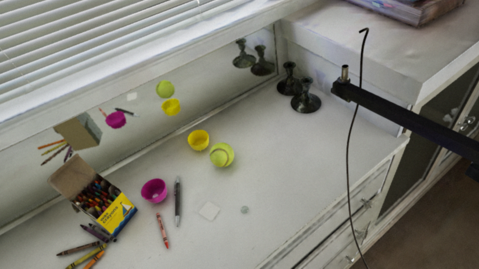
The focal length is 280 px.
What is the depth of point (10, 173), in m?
0.635
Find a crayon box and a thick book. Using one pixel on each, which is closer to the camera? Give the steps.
Crayon box: at (79, 170), depth ≈ 59.3 cm
Thick book: at (400, 8), depth ≈ 74.0 cm
Comparison: 59.3 < 74.0
Closer: crayon box
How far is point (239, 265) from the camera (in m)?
0.569
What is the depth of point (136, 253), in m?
0.611
